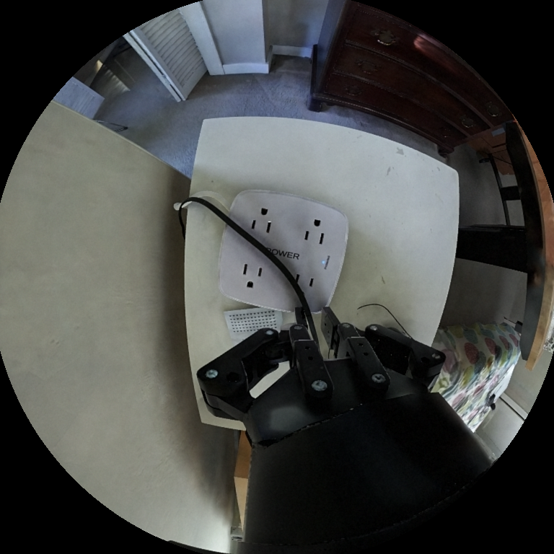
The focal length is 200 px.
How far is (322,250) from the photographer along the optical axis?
0.527 ft

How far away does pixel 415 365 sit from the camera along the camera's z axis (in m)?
0.08

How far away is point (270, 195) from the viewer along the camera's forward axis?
152 mm

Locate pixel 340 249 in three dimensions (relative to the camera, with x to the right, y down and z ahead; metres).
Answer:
(0.054, -0.023, 0.160)

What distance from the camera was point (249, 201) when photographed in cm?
15.3

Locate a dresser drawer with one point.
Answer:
(397, 106)

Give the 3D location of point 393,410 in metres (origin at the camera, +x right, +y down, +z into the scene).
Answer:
(0.026, 0.030, 0.032)

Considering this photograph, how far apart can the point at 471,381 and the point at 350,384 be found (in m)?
1.17

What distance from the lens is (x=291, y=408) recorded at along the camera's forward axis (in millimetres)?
62

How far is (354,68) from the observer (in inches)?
15.25

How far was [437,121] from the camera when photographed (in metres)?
0.50

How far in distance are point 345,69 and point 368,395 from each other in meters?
0.92

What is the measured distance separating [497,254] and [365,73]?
0.75 meters

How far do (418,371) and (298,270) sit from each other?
0.12 metres

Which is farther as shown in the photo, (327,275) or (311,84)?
(311,84)

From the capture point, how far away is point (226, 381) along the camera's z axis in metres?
0.07

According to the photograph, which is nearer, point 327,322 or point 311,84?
point 327,322

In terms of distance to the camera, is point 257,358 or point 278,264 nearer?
point 257,358
